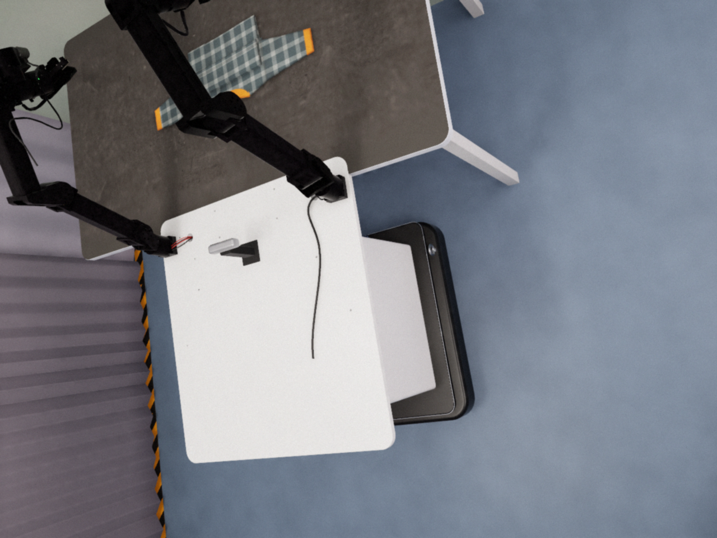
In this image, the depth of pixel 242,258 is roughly 1.59 meters.
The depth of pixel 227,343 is 1.61 meters.
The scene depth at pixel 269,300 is 1.54 meters.
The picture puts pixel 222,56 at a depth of 1.66 meters.
